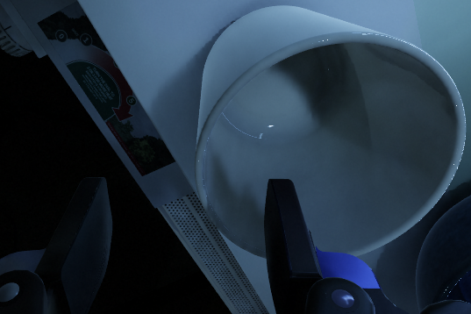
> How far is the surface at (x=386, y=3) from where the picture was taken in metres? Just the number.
0.196
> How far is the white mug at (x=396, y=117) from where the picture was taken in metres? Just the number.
0.154
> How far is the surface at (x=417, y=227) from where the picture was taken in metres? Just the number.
0.275
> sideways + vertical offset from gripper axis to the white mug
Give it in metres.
right: 0.086 / up: 0.006
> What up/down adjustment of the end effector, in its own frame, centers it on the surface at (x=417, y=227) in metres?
down: 0.119
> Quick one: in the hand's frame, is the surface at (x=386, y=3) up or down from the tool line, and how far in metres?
up: 0.042
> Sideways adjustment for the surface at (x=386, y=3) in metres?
right: 0.103
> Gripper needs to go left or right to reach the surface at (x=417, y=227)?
right
